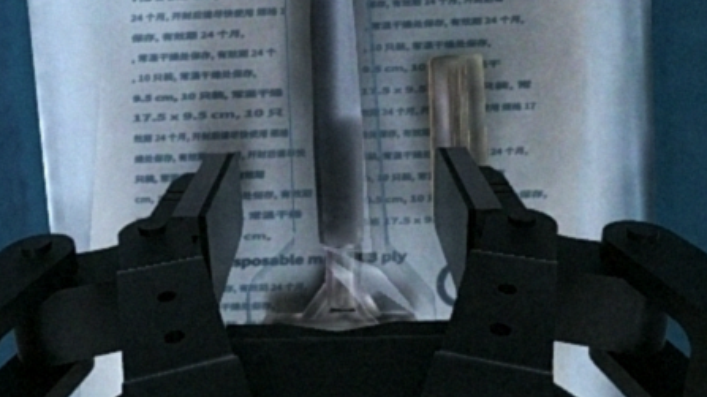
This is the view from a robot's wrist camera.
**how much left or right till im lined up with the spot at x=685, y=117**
right by 9.5 cm

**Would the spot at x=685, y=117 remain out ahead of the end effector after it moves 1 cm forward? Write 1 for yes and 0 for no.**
1

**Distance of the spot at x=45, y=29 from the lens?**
about 17.6 cm

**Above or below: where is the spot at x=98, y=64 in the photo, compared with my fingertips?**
above

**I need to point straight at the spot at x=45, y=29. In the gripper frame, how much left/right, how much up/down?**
left by 8.0 cm, up by 3.4 cm

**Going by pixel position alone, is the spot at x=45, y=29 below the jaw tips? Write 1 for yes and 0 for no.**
0

